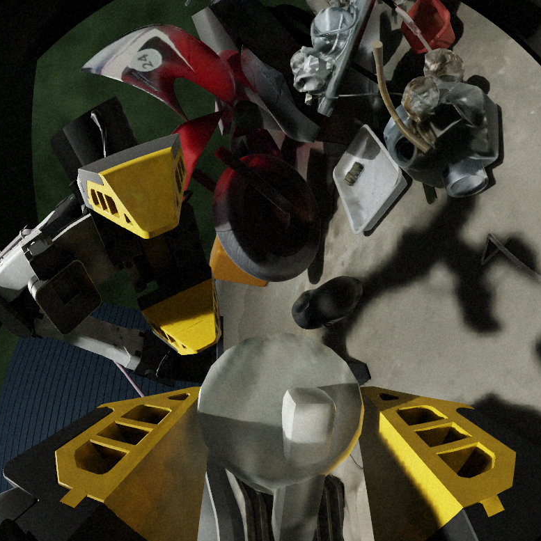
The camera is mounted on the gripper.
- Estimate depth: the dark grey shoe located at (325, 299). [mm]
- 746 mm
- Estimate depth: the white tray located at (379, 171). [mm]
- 712 mm
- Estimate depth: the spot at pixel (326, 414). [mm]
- 58 mm
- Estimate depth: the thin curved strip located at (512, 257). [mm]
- 312 mm
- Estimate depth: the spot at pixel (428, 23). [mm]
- 500 mm
